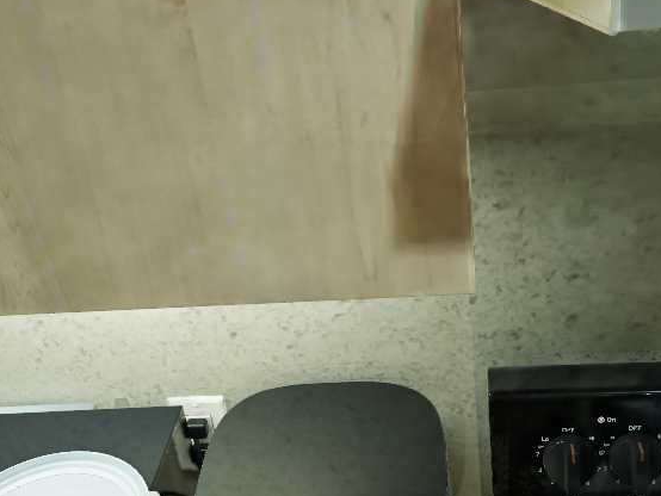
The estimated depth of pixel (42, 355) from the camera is forty-three inches.
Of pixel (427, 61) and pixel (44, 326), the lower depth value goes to pixel (427, 61).
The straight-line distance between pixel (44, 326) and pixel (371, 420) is sixteen inches.
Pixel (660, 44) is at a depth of thirty-three inches.
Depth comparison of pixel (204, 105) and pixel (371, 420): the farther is pixel (371, 420).
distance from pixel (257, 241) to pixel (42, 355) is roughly twenty-two inches
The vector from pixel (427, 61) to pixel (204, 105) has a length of six inches.
